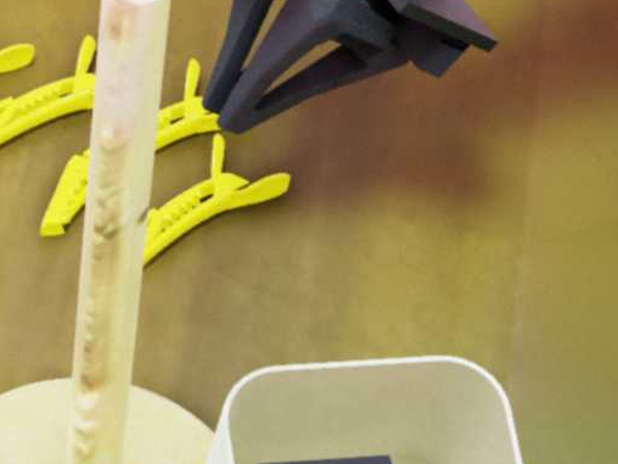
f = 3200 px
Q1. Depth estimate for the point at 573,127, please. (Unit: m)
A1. From where the picture was taken, the point at 573,127 is about 1.41m away.

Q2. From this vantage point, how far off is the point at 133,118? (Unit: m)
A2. Measured from the camera, the point at 133,118 is 1.03m away.

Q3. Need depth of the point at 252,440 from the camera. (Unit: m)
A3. The distance from the camera to the point at 252,440 is 1.20m.

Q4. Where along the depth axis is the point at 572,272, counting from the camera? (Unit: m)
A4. From the viewpoint of this photo, the point at 572,272 is 1.36m away.

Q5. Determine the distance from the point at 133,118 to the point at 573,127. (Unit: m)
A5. distance from the point at 133,118 to the point at 573,127 is roughly 0.42m

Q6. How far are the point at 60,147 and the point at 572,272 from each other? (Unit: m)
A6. The straight-line distance between the point at 60,147 and the point at 572,272 is 0.23m.

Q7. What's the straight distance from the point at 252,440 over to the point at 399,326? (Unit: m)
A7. The real-world distance between the point at 252,440 and the point at 399,326 is approximately 0.16m.

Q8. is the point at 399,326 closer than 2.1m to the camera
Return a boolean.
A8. True

